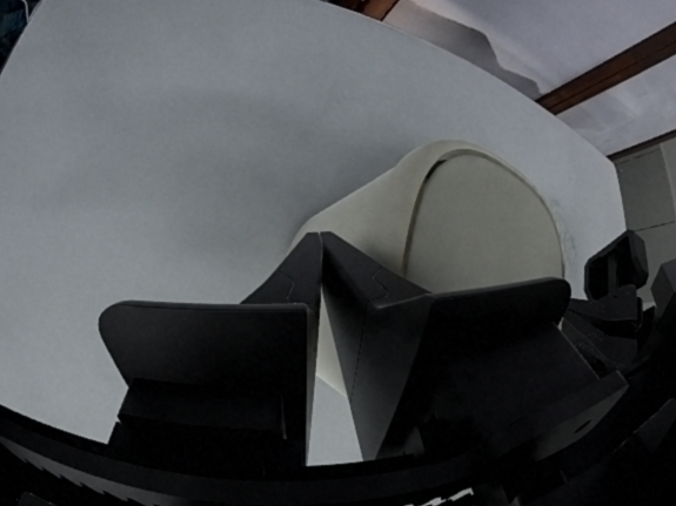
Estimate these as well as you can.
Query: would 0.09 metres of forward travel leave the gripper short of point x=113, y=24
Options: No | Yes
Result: Yes
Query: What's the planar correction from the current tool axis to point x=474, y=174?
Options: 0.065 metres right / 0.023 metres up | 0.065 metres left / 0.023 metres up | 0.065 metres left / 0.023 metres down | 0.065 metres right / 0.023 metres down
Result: 0.065 metres right / 0.023 metres up
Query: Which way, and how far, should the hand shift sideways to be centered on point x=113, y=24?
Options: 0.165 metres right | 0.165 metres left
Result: 0.165 metres left
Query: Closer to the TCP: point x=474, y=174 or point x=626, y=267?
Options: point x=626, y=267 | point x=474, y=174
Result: point x=474, y=174
